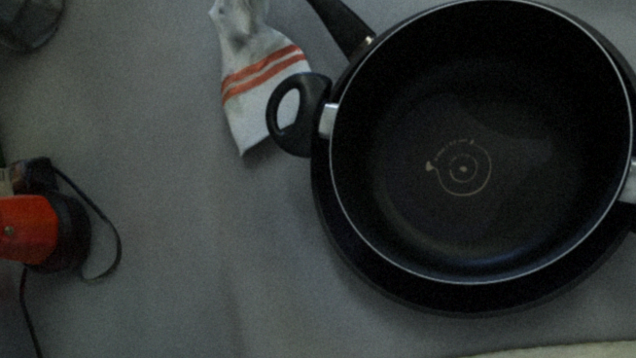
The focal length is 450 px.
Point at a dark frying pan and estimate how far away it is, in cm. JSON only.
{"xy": [457, 161], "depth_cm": 49.1}
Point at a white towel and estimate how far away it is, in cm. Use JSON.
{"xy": [246, 10], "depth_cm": 51.5}
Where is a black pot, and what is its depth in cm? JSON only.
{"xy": [525, 87], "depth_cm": 46.5}
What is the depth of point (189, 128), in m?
0.624
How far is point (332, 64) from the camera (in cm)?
55.0
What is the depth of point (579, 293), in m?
0.458
